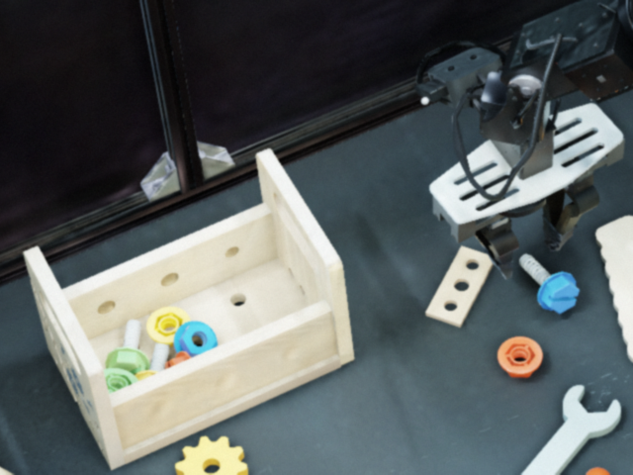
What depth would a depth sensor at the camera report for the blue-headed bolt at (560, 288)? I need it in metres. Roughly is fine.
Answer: 1.8 m
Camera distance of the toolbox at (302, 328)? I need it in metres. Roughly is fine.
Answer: 1.8 m
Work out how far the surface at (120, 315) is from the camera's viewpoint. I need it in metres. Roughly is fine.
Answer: 1.8 m
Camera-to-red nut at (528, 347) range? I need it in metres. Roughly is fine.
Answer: 1.8 m
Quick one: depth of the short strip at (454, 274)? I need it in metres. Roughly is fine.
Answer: 1.9 m
